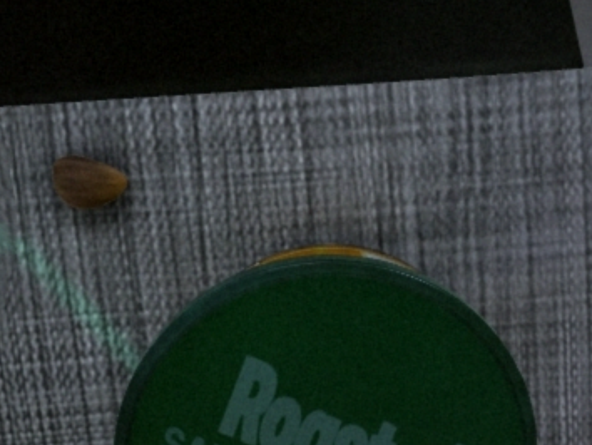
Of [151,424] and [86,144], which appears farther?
[86,144]

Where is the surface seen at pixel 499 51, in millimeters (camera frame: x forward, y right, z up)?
(235, 54, 45)

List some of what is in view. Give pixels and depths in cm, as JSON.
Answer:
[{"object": "almond", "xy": [86, 189], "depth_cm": 23.0}]

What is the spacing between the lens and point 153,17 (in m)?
0.23

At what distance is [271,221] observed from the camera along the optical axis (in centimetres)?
24.0

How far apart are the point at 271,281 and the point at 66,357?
0.10 meters

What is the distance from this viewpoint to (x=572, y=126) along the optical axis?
23.8 centimetres

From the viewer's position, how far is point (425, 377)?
0.590 feet

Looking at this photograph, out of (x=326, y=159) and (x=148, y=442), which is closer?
(x=148, y=442)

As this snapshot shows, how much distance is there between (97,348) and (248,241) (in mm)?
52

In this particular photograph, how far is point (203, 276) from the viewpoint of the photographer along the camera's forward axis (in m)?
0.24

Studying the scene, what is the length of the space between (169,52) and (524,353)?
12.9cm

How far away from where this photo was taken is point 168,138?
23.4 centimetres

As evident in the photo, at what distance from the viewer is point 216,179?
0.778 ft

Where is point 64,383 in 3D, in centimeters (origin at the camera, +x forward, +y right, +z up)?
(24.9, -6.6, -4.6)

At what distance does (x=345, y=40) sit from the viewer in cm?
23.3

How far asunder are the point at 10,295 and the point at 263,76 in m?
0.09
